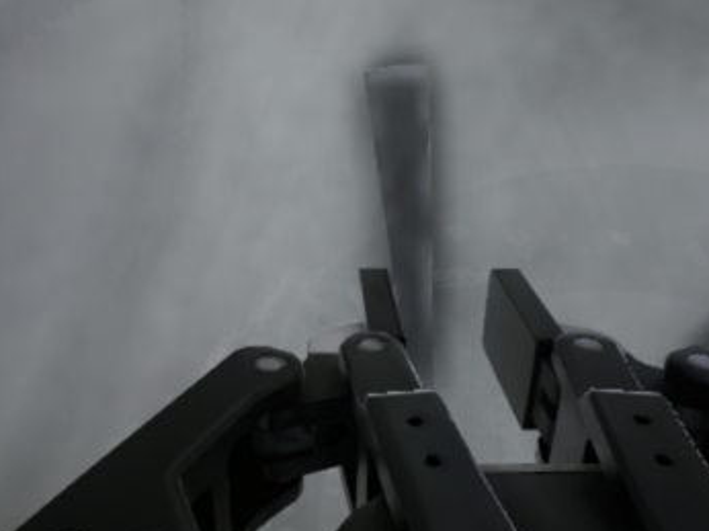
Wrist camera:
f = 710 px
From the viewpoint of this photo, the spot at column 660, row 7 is 195 millimeters away.
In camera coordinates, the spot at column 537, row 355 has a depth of 137 millimeters.
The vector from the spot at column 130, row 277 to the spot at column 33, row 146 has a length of 68 millimeters.
